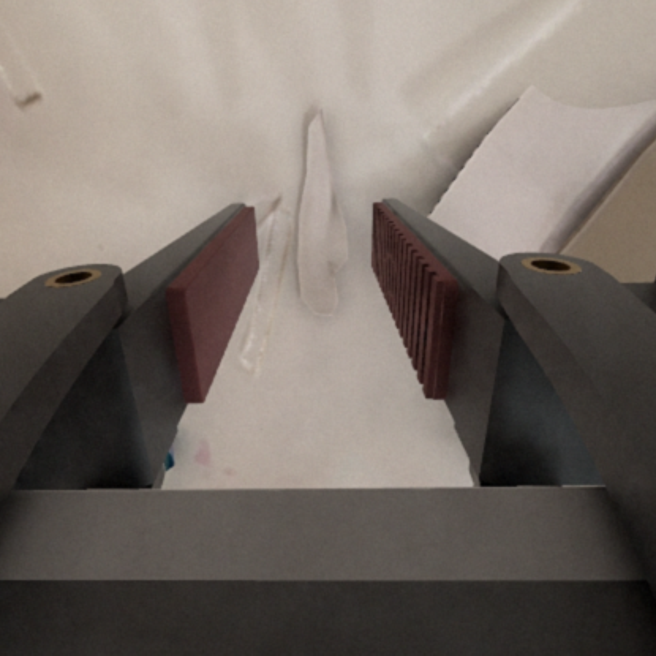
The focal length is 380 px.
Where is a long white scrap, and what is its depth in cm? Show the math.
Position in the image: (323, 207)
Endpoints: (322, 118), (322, 316)
Size in the image = 316 - 118 = 198 px
True size ≈ 7.9 cm
Depth = focal length × true size / size in the image = 380 × 7.9 / 198 = 15.2 cm
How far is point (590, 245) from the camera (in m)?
0.140
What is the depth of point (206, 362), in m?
0.067
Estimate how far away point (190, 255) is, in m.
0.070
